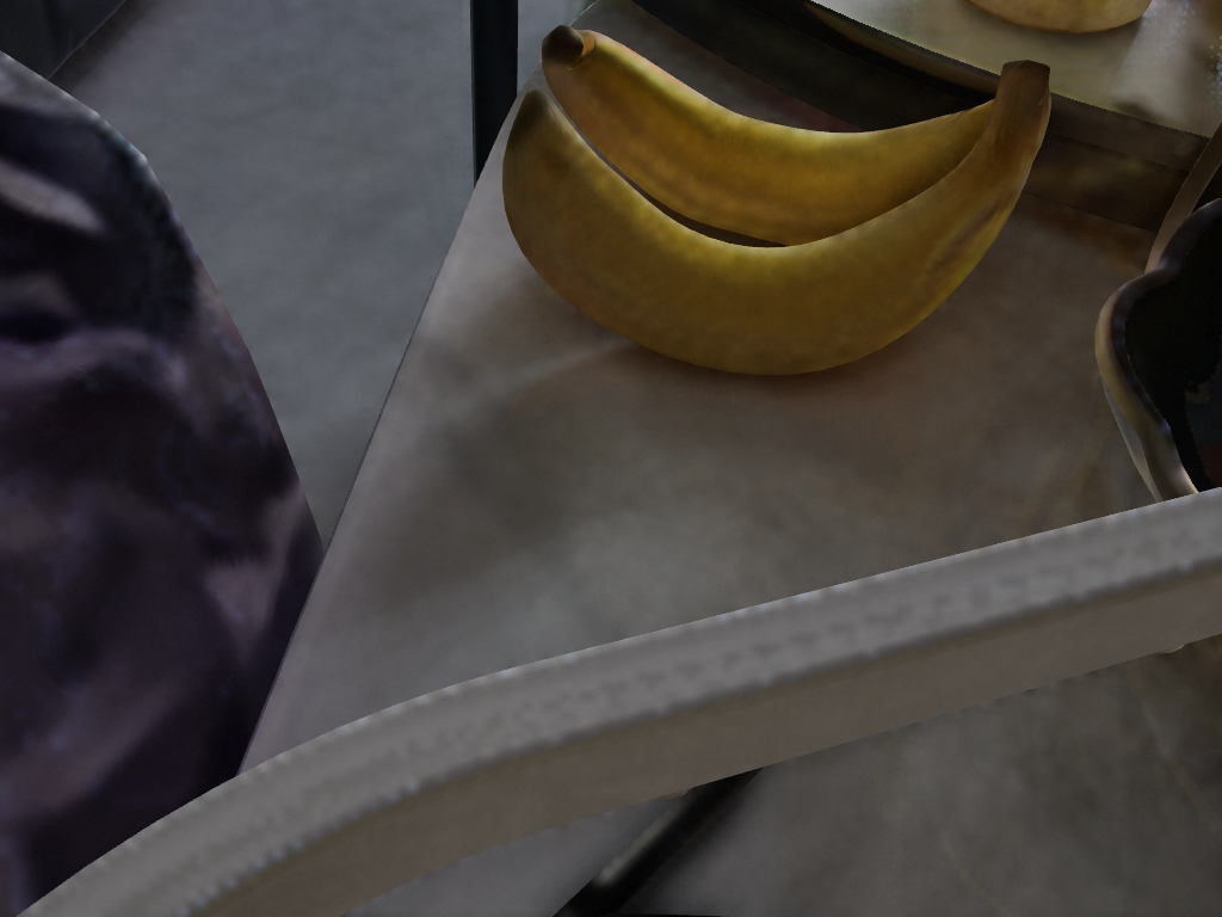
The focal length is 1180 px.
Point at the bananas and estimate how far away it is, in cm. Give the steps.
Position in the image: (629, 260)
Edge pixels: (502, 188), (1003, 225)
Size in the image = √((1003 - 502)² + (225 - 188)²) = 502 px
Real size ≈ 11.8 cm
Depth = focal length × real size / size in the image = 1180 × 11.8 / 502 = 27.7 cm
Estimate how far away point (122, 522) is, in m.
0.226
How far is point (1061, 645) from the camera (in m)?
0.162
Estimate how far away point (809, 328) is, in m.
0.289
